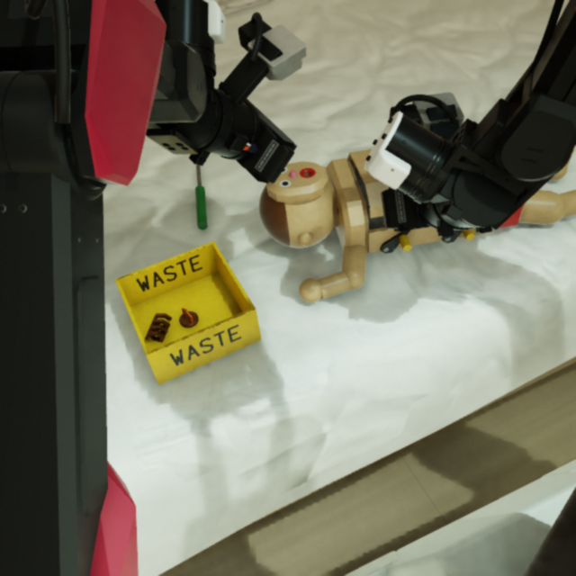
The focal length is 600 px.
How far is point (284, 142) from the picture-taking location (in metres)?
0.59

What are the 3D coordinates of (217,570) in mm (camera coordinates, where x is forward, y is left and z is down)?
(1103, 129, 515)

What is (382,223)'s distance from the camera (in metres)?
0.77

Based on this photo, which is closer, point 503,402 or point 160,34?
point 160,34

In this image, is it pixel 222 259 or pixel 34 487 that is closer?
pixel 34 487

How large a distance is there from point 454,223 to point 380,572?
0.31m

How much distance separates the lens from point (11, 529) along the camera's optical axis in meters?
0.29

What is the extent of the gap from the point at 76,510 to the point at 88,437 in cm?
3.4

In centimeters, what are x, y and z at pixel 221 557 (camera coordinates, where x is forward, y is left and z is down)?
(111.7, 12.2, 49.8)

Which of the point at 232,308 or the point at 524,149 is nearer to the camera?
the point at 524,149

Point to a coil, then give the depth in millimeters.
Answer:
(152, 328), 703 millimeters

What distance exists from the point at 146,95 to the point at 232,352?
41.4 cm

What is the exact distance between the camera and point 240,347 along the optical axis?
70.3cm

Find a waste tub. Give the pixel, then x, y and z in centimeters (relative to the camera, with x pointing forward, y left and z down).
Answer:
(219, 333), at (66.8, 7.6, 5.0)

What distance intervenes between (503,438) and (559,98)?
944 millimetres

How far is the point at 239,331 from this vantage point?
2.240 ft

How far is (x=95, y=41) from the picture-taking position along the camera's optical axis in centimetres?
28.1

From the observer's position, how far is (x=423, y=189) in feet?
1.71

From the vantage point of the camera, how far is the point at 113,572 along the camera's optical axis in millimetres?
307
